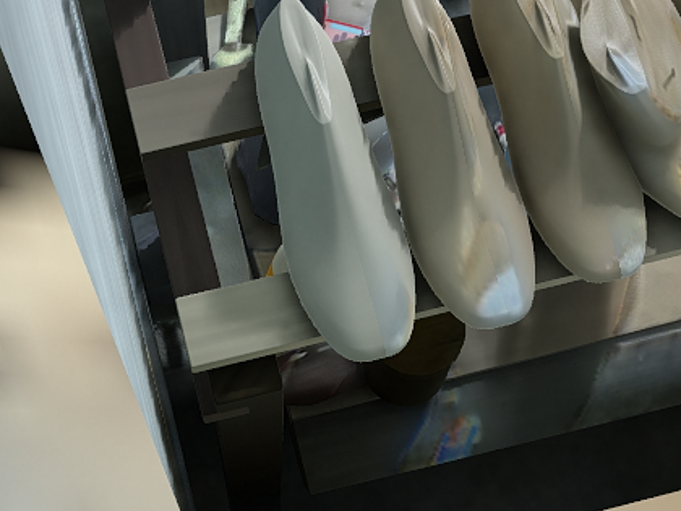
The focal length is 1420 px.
<question>What is the true 3D distance from the spot at pixel (678, 137) to the spot at pixel (161, 213) in cm? Just the number.</question>
<answer>36.2</answer>
<question>What depth does the camera see the spot at pixel (325, 39) at in cm? Just the number.</question>
<answer>96.3</answer>
<question>For this image, determine the depth of the spot at pixel (365, 184). Use cm. Just the number.</question>
<answer>94.1</answer>
